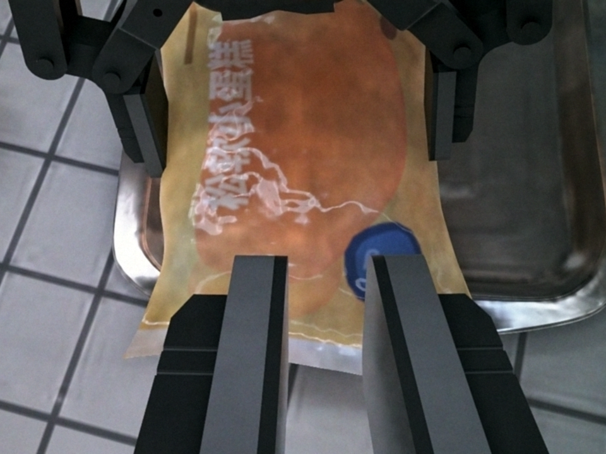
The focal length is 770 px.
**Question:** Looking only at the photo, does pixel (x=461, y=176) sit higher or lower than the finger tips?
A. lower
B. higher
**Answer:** B

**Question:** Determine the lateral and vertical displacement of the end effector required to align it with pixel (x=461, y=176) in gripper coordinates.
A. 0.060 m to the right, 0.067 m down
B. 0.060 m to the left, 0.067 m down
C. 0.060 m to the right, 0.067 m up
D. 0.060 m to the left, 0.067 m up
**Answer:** A

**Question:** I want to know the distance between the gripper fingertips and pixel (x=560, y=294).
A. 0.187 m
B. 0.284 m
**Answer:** A

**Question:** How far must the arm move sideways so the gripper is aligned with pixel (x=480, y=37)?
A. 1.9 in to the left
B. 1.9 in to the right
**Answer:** B

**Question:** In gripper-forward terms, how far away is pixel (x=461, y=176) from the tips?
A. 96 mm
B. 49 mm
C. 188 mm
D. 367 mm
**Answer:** C

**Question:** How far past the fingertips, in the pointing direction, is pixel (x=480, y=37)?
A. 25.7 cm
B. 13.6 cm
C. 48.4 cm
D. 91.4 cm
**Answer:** B

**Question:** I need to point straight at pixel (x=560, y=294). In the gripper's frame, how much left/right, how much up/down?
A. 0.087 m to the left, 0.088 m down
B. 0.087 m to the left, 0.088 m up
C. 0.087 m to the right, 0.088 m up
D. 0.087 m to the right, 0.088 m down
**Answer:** D

